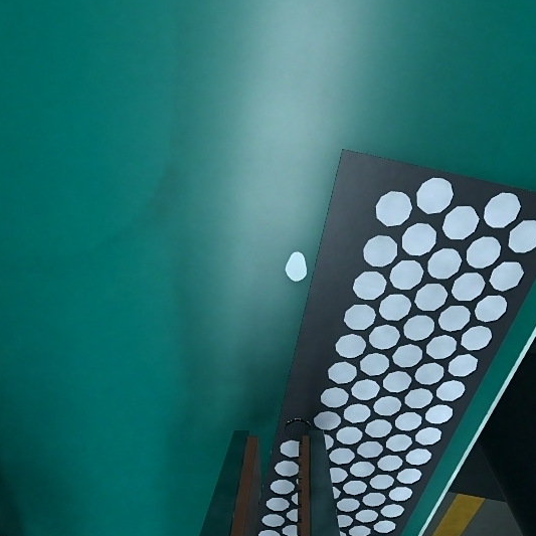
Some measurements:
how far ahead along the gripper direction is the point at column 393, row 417 approx. 20 mm
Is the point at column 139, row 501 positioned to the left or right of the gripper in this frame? left
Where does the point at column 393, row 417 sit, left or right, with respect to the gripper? right
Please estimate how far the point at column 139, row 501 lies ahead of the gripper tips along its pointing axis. approx. 24 mm
